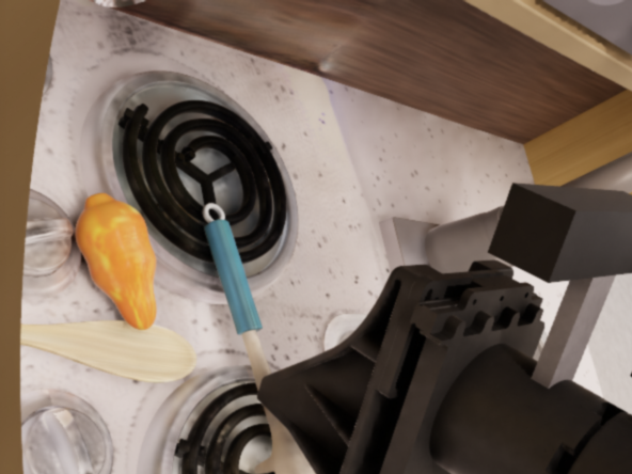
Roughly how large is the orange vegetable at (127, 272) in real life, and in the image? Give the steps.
True size ≈ 6.5 cm
Endpoints: (94, 194), (150, 326)
Size in the image = sqrt((150 - 94)^2 + (326 - 194)^2) = 143 px
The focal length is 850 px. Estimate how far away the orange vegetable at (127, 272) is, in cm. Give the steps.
Distance = focal length * true size / size in the image = 850 * 6.5 / 143 = 38.6 cm
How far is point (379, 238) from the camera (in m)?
0.581
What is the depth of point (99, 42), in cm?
45.2
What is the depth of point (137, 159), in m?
0.421
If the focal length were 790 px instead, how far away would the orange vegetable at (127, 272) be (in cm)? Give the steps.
Distance = focal length * true size / size in the image = 790 * 6.5 / 143 = 35.9 cm
